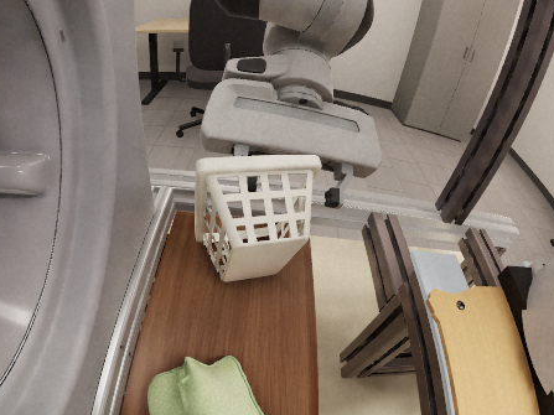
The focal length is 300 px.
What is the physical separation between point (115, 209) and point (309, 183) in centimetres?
15.2

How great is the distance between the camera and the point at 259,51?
169.9cm

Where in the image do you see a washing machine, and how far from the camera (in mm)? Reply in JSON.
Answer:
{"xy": [94, 62], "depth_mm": 151}

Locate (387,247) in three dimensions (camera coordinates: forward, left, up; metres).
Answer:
(0.329, -0.128, -0.044)

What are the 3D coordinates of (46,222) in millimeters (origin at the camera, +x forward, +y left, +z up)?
(167, 162, -8)

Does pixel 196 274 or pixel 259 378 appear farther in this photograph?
pixel 196 274

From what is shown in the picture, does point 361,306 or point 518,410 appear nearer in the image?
point 518,410

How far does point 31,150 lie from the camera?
6.38 inches

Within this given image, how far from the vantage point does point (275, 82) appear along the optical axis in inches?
12.00

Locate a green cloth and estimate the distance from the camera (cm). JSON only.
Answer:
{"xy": [224, 411], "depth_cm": 17.4}

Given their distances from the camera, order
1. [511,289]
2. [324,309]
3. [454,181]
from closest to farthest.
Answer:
[511,289], [454,181], [324,309]

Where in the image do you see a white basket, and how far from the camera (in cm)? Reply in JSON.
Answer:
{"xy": [248, 265], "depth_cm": 26.3}

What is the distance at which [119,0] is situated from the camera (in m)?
0.146

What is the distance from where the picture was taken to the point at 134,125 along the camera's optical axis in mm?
219

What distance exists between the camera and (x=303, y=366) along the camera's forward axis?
24.9 cm

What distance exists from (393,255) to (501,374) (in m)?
0.180

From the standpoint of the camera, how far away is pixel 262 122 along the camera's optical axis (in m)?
0.297

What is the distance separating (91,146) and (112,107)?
0.032m

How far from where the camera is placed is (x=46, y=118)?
6.15 inches

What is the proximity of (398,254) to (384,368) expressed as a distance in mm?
157
